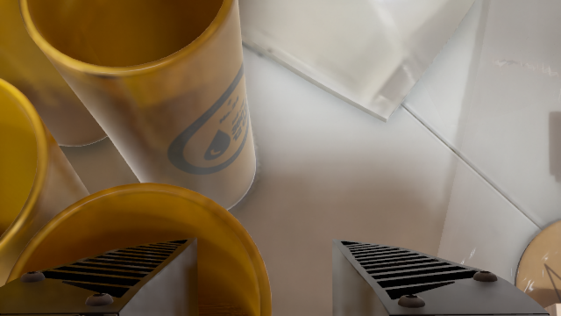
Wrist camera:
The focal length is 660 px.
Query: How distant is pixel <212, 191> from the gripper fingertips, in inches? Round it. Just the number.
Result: 5
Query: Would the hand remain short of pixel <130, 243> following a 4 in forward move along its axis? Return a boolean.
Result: false
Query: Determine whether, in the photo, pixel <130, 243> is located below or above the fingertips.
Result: above
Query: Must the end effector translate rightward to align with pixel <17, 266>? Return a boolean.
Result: false
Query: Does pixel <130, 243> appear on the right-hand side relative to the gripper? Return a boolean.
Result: false
